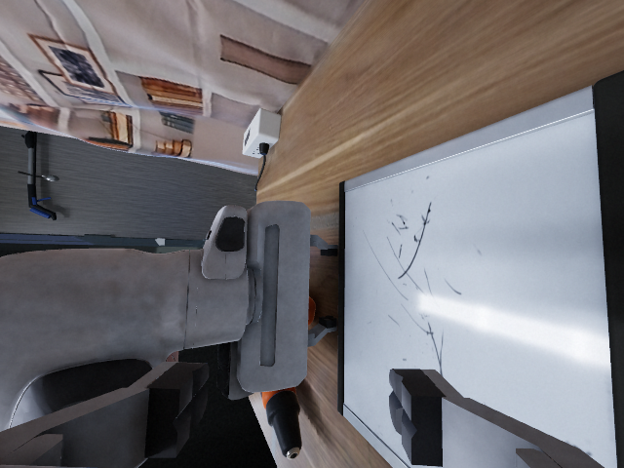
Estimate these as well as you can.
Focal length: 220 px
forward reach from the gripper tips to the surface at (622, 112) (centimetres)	1.5
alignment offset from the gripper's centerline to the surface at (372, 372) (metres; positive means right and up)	[0.065, -0.075]
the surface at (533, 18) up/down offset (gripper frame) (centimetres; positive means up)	19.1
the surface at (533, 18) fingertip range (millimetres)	242
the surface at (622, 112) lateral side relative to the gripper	right
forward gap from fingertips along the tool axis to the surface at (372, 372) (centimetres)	15.0
